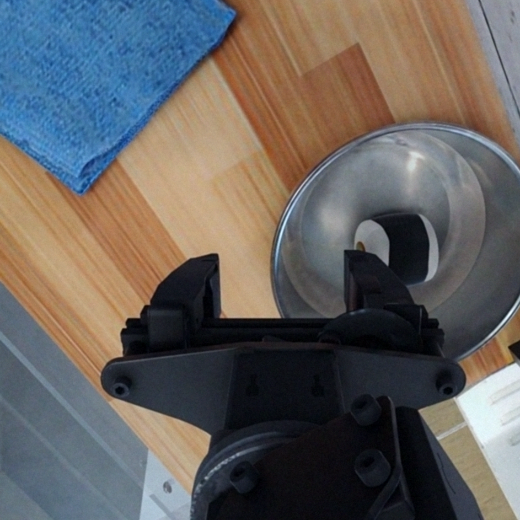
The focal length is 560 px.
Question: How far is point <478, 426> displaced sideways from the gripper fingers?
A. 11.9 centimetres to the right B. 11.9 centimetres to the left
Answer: A.

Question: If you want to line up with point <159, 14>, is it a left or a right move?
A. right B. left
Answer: B.

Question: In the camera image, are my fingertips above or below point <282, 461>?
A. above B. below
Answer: A.

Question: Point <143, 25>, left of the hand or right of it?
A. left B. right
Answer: A.

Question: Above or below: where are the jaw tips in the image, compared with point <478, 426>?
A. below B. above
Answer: B.

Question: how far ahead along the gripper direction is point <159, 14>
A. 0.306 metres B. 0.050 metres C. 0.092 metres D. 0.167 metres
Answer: B.

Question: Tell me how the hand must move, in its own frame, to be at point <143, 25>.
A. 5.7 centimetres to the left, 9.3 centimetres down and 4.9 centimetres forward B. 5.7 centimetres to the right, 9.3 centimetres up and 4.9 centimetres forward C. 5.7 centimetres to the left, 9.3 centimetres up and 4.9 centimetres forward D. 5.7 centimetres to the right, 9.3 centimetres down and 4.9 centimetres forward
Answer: C.

